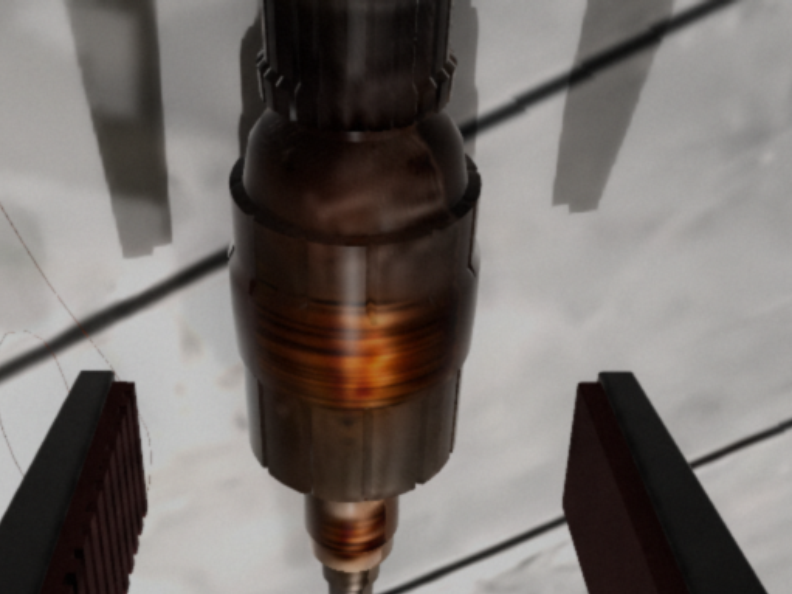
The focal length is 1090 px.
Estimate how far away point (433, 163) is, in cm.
13.6
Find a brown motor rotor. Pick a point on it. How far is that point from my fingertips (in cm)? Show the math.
Where the fingertips would meet: at (355, 431), depth: about 15.6 cm
Brown motor rotor: at (316, 323), depth: about 14.2 cm
Forward = object depth - fingertip depth = 14.2 - 15.6 = -1.4 cm
Right of the fingertips: about -0.5 cm
Down from the fingertips: about -1.5 cm
Distance = sqrt(forward^2 + right^2 + down^2) = sqrt((-1.4)^2 + (-0.5)^2 + (-1.5)^2) = 2.1 cm
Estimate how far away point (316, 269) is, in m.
0.14
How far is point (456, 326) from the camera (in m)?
0.15
